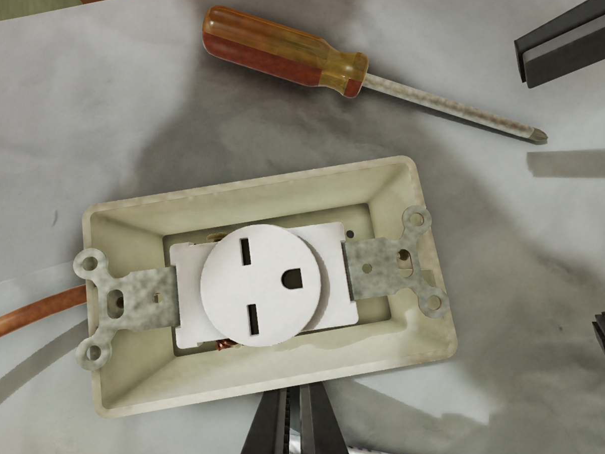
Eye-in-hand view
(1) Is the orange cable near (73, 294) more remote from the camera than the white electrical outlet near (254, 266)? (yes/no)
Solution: yes
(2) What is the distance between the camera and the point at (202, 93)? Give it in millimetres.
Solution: 149 mm
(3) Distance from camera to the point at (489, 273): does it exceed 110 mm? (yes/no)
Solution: yes
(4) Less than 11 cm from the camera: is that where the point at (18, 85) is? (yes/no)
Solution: no
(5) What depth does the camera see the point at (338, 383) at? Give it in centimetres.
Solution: 13.0 cm
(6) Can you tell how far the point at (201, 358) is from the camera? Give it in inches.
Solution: 4.6 in
